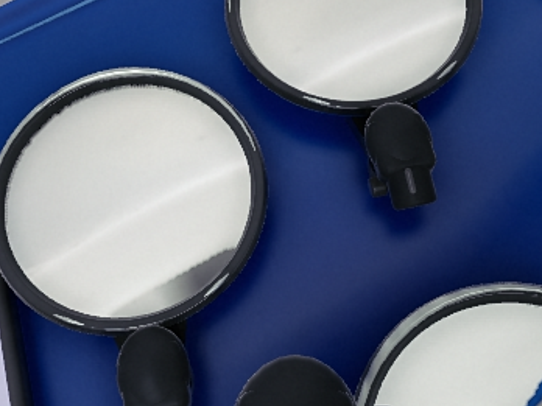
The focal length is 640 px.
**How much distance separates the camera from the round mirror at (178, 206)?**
roughly 180 mm

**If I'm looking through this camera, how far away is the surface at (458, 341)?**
roughly 153 mm

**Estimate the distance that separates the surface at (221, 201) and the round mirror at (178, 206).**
roughly 12 mm

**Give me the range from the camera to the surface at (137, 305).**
roughly 172 mm

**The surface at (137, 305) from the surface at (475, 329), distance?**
roughly 87 mm

